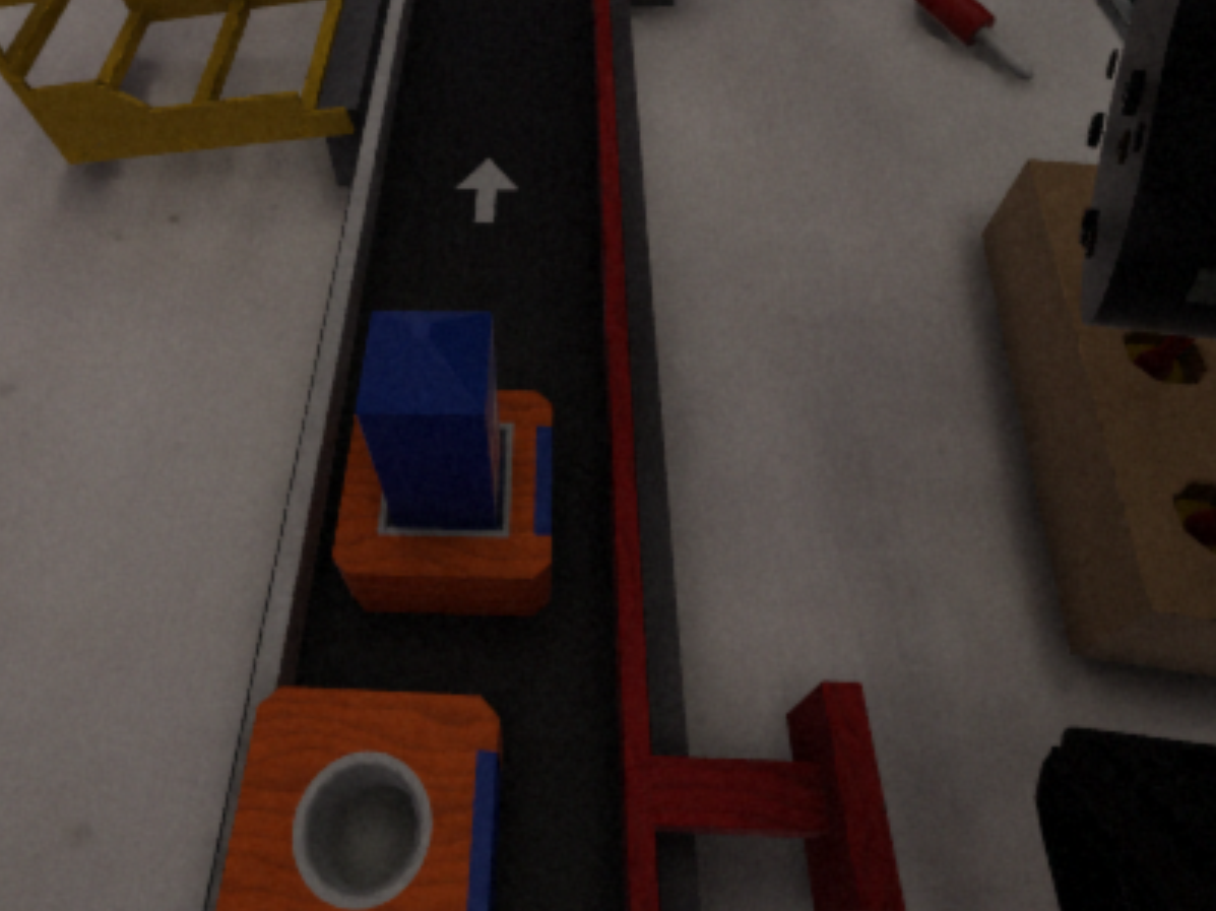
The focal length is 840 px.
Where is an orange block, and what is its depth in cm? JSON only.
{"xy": [367, 830], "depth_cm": 22.0}
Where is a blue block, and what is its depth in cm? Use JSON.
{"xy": [425, 403], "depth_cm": 19.1}
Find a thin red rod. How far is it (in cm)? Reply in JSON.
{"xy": [1205, 525], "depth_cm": 25.4}
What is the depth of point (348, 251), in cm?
32.3
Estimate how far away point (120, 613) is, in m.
0.293
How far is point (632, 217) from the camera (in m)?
0.351
